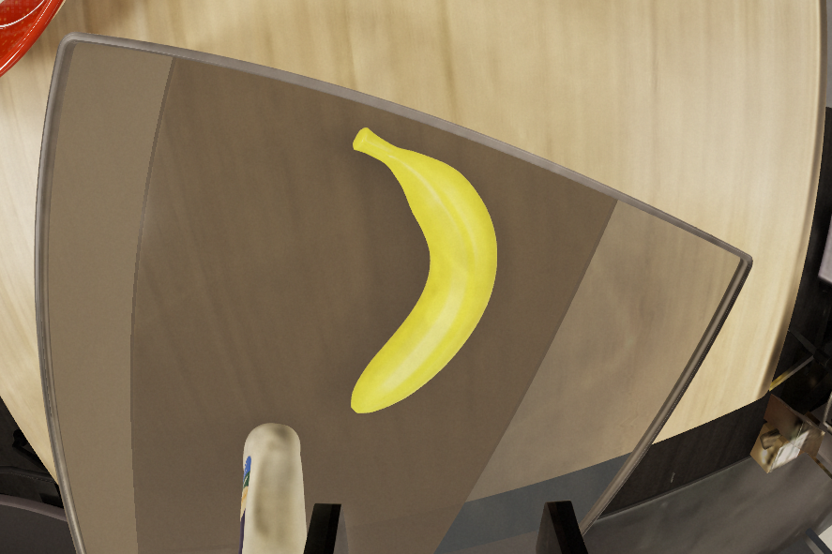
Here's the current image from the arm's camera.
Which do the jaws come closer to, the spot at pixel (x=797, y=287) or the yellow banana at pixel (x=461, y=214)? Answer in a sentence.
The closer one is the yellow banana.
how far is the spot at pixel (x=52, y=34) off the gripper centerline, left or right? Tell me briefly.
Estimate: 20.1cm to the left.
How far forward of the tool tip is the spot at pixel (x=52, y=34), along the tool axis? Tell me briefly.
About 12.0cm.
